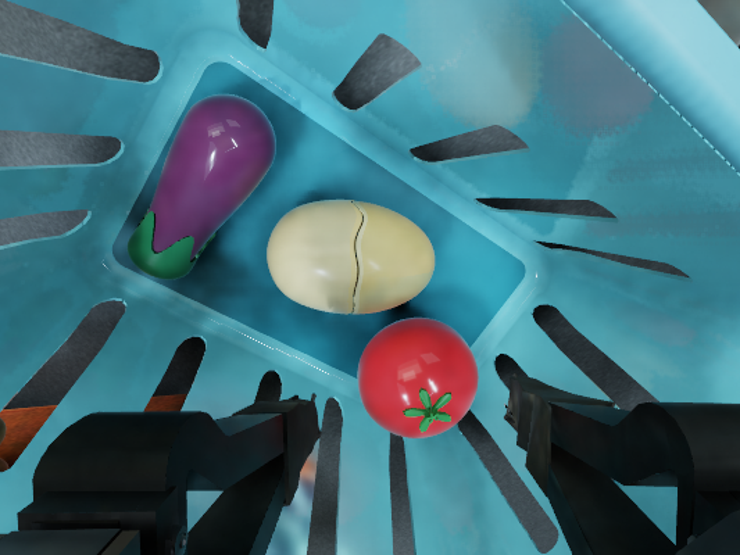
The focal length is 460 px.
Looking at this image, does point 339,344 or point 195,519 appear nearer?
point 195,519

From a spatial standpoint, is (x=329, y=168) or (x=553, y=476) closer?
(x=553, y=476)

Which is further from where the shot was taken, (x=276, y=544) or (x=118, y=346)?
(x=118, y=346)

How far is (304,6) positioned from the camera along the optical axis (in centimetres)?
10.7

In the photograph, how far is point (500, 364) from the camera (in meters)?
0.233

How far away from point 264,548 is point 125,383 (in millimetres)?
84

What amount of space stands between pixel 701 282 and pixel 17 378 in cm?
20.1

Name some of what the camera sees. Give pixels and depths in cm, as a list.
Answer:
- toy tomato [399, 389]: 17.7 cm
- toy egg [407, 258]: 16.1 cm
- toy eggplant [204, 151]: 14.9 cm

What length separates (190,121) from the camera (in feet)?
0.491

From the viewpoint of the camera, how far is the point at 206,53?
166 millimetres

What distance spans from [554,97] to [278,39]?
0.301ft

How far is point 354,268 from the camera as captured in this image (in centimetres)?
15.6

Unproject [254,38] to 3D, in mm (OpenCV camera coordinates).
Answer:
(-41, -86, 169)

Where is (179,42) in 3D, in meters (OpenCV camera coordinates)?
(-0.063, -0.079, 0.159)

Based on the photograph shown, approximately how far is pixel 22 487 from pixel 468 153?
0.596ft

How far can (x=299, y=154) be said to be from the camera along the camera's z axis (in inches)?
7.19

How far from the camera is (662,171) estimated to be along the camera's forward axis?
8.4 cm

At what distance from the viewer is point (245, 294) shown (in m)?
0.201
